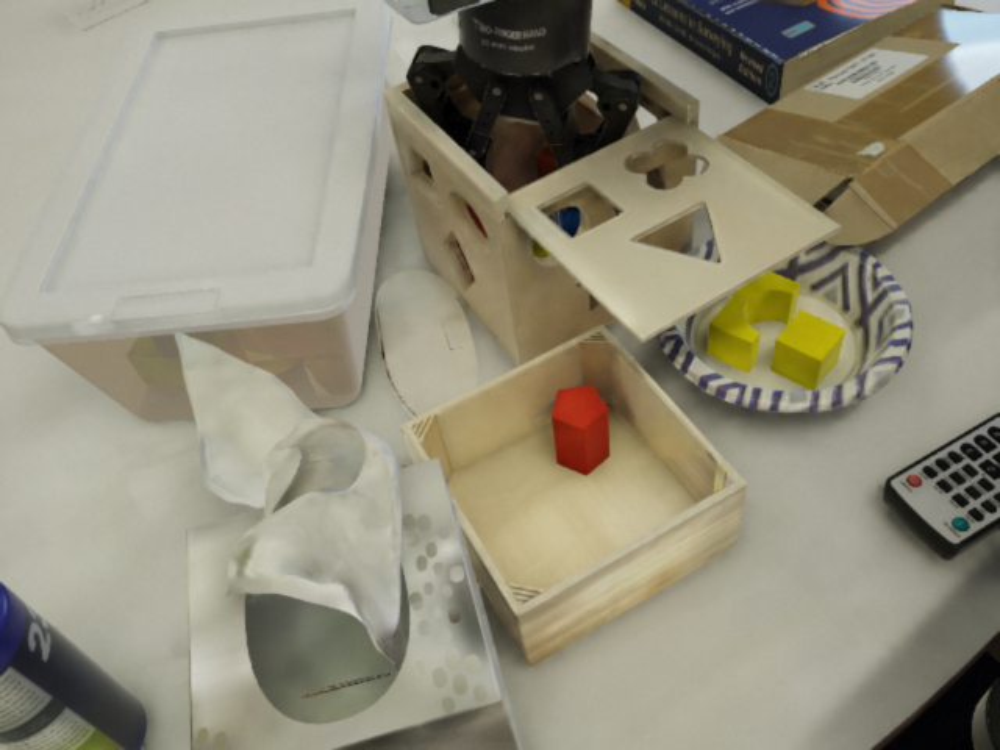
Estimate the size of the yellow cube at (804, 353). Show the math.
Real size: about 4.2 cm
Endpoints: (791, 381), (822, 318)
Size in pixels = sqrt((822 - 791)^2 + (381 - 318)^2) = 70 px
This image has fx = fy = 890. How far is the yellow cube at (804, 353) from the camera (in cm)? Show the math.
Distance = focal length * real size / size in pixels = 890 * 4.2 / 70 = 53.4 cm
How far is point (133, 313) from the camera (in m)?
0.480
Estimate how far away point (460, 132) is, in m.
0.563
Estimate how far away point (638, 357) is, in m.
0.577
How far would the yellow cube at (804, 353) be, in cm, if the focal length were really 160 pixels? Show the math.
Distance = focal length * real size / size in pixels = 160 * 4.2 / 70 = 9.6 cm
